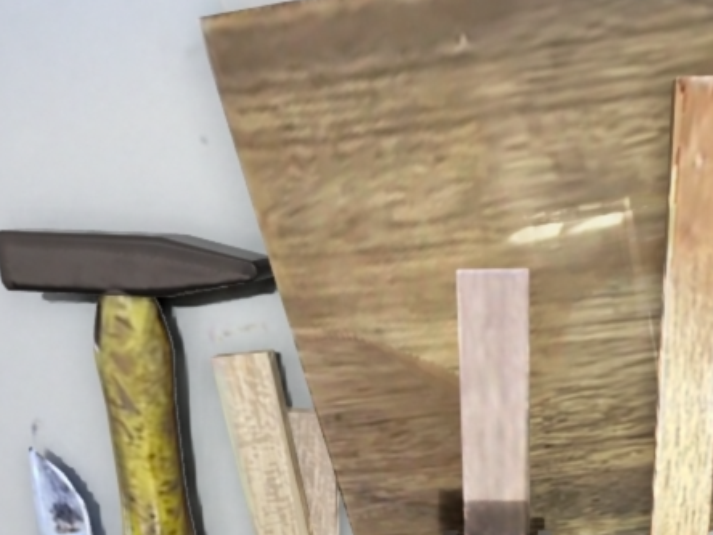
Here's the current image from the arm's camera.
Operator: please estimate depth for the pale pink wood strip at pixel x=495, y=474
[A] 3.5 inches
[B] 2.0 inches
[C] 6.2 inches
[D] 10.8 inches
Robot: C
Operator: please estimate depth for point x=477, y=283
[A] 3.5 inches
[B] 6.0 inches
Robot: B
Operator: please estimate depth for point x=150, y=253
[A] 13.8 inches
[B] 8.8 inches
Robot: B
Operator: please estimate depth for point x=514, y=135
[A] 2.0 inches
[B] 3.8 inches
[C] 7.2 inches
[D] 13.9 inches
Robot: C
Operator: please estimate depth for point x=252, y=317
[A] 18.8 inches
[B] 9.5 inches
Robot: B
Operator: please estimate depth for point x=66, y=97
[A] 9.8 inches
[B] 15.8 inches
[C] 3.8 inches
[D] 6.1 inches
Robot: A
